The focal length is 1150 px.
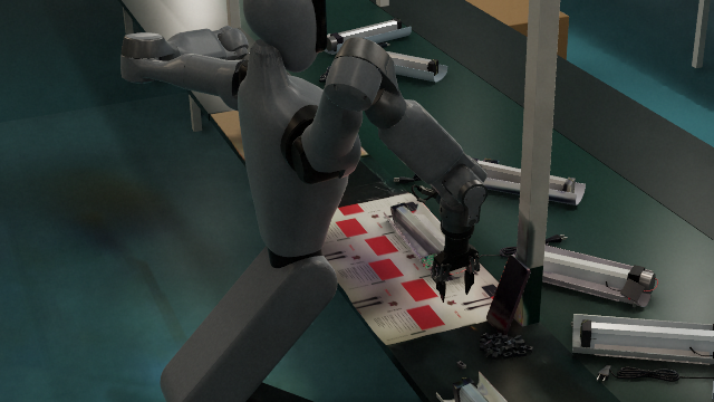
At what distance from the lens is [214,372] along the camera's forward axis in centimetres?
260.5

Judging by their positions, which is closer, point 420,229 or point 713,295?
point 713,295

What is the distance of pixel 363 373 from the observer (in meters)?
3.674

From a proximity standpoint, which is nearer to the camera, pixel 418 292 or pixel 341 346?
pixel 418 292

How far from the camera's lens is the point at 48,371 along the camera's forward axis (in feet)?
12.221

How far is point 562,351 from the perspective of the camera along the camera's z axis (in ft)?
8.060

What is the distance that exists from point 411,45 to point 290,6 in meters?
1.939

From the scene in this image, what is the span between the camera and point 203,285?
13.722 feet

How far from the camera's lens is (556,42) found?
2262mm

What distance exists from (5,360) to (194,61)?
1580mm

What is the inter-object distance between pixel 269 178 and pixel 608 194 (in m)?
1.100

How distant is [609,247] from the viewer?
2.855m

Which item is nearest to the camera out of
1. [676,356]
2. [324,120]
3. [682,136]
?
[324,120]

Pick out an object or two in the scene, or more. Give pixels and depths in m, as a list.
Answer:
- phone (503, 300): 2.515 m

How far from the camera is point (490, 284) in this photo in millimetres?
2706

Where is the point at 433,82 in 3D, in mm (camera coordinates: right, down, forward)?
(259, -403, 3886)

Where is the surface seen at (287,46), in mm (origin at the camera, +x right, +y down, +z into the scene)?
(-144, -320, 2376)

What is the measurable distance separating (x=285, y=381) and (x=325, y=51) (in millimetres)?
1242
